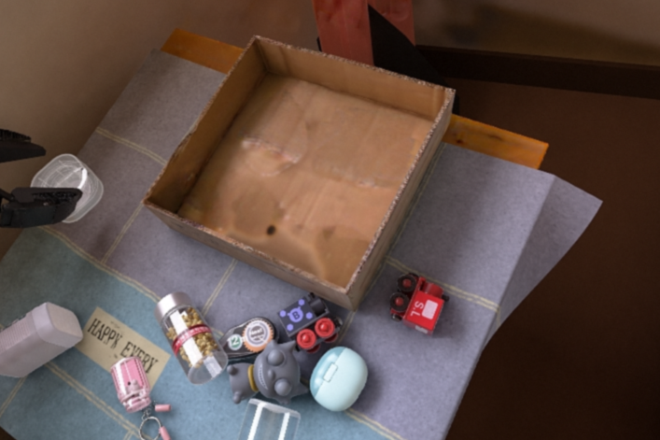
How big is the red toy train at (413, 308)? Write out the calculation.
True size: about 4.7 cm
Edges: (405, 325), (427, 282)
Size in the image = sqrt((427 - 405)^2 + (325 - 282)^2) = 48 px
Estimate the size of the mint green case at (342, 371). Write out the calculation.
True size: about 5.8 cm
Edges: (321, 405), (355, 353)
Size in the image = sqrt((355 - 321)^2 + (405 - 353)^2) = 62 px
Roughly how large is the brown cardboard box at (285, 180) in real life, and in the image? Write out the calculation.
True size: about 25.8 cm
Edges: (245, 263), (346, 58)
Size in the image = sqrt((346 - 245)^2 + (263 - 58)^2) = 229 px
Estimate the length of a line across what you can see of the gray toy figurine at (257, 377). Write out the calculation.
True size: about 6.8 cm
Edges: (230, 384), (299, 367)
Size in the image = sqrt((299 - 230)^2 + (384 - 367)^2) = 71 px
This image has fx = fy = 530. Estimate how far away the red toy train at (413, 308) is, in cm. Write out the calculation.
Depth = focal length * true size / size in the image = 530 * 4.7 / 48 = 51.9 cm
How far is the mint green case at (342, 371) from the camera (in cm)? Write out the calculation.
Depth = focal length * true size / size in the image = 530 * 5.8 / 62 = 49.6 cm
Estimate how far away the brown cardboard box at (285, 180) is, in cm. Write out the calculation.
Depth = focal length * true size / size in the image = 530 * 25.8 / 229 = 59.7 cm
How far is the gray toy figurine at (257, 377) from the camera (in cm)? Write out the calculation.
Depth = focal length * true size / size in the image = 530 * 6.8 / 71 = 50.8 cm
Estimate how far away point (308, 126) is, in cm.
63.5
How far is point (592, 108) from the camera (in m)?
1.167
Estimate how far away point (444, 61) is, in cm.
123.6
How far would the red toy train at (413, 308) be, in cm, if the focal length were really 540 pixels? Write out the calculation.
Depth = focal length * true size / size in the image = 540 * 4.7 / 48 = 52.9 cm
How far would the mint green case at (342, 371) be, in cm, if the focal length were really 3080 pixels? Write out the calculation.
Depth = focal length * true size / size in the image = 3080 * 5.8 / 62 = 288.1 cm
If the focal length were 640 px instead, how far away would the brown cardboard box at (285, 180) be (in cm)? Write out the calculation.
Depth = focal length * true size / size in the image = 640 * 25.8 / 229 = 72.1 cm
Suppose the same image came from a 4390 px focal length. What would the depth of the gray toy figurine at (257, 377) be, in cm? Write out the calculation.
Depth = focal length * true size / size in the image = 4390 * 6.8 / 71 = 420.5 cm
